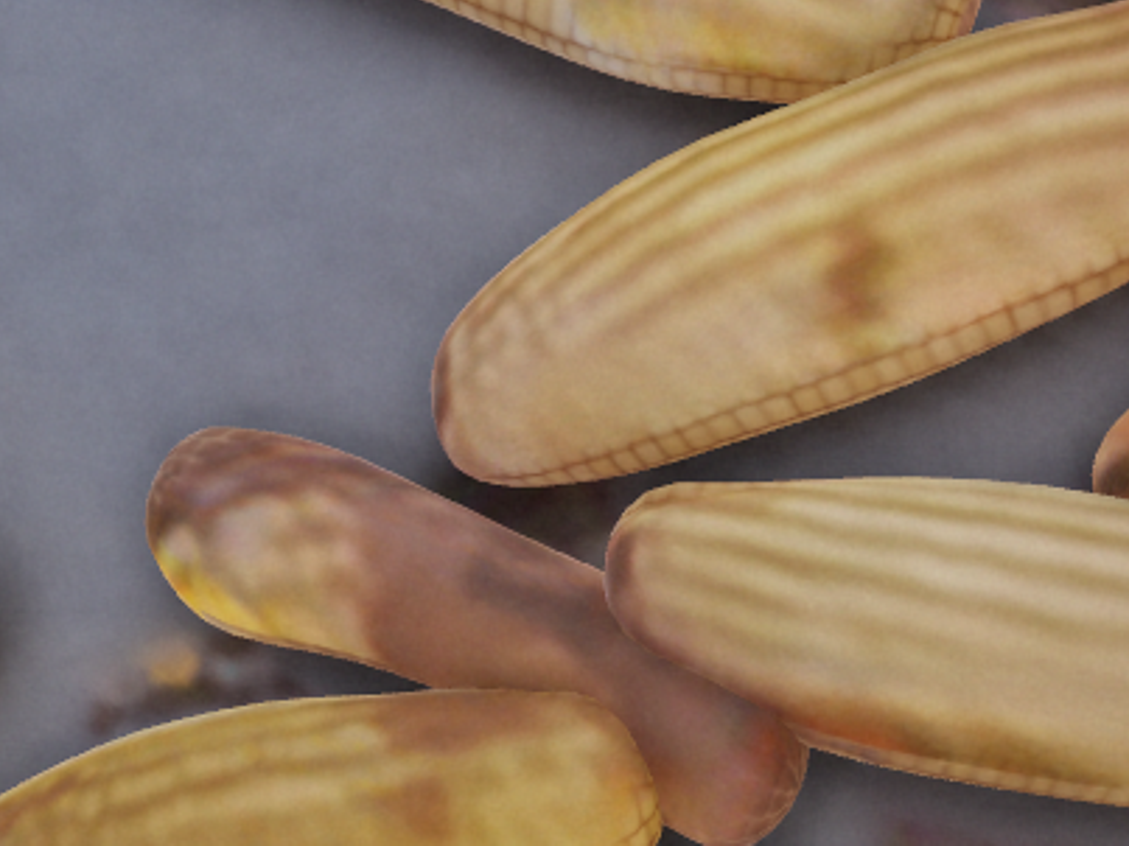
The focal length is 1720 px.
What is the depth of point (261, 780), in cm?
29.7
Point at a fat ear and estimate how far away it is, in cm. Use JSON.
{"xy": [1032, 161], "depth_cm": 29.4}
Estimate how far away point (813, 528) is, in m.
0.29
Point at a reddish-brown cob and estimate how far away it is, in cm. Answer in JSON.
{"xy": [528, 614], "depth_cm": 30.4}
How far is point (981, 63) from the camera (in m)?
0.30
